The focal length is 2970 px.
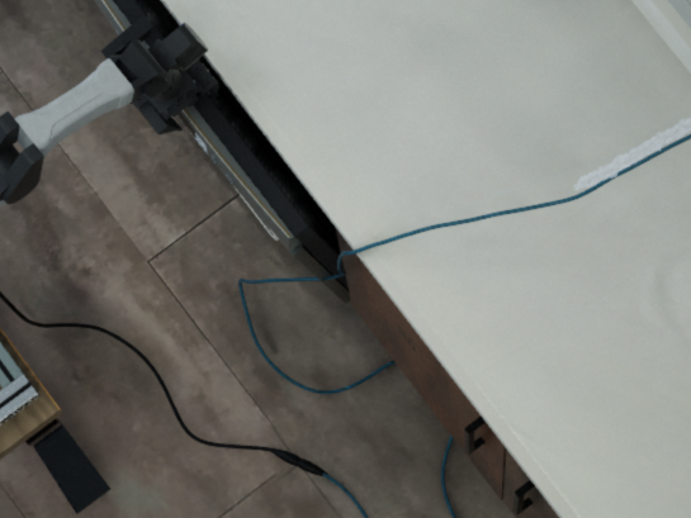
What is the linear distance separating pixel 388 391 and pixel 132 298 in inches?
19.82

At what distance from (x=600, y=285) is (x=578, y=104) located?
0.289 m

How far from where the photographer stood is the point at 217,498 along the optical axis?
17.630 ft

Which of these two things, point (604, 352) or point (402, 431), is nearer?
point (604, 352)

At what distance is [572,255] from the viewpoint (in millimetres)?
4568

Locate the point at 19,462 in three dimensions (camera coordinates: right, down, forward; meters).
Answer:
(-0.594, 0.372, 5.403)

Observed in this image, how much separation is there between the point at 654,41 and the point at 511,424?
64.7 centimetres

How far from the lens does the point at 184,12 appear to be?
467.6cm

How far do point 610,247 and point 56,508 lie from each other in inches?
52.16

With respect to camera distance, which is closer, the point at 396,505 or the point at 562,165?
the point at 562,165

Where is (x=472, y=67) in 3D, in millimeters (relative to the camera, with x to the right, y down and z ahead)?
(198, -299, 4637)

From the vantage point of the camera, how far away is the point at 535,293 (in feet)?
14.954

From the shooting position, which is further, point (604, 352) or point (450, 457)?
point (450, 457)

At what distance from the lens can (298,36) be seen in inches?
183.46

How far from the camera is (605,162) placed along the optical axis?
4.596m

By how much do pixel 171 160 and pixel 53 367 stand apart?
44.4 cm

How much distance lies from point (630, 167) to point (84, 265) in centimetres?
142.0

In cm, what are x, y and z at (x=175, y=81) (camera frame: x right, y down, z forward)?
(-26.4, -27.6, 460.7)

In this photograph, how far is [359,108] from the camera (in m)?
4.631

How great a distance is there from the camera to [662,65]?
4.624m

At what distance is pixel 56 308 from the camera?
17.912 feet
